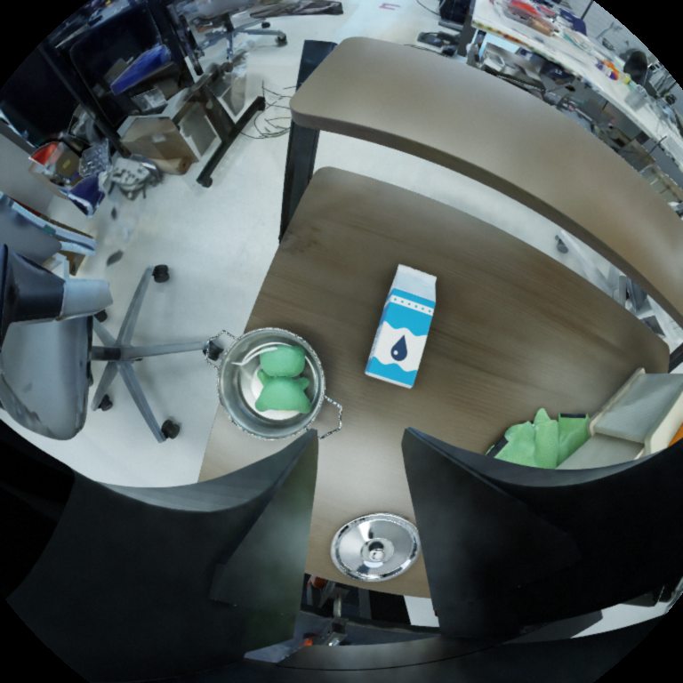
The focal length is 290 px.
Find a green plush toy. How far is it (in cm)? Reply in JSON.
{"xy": [289, 363], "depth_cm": 24.6}
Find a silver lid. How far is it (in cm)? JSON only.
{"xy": [373, 559], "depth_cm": 24.7}
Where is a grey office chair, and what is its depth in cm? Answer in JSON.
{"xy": [59, 382], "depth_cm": 47.0}
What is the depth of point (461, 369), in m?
0.27
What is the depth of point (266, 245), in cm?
101.8
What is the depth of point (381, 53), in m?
0.17
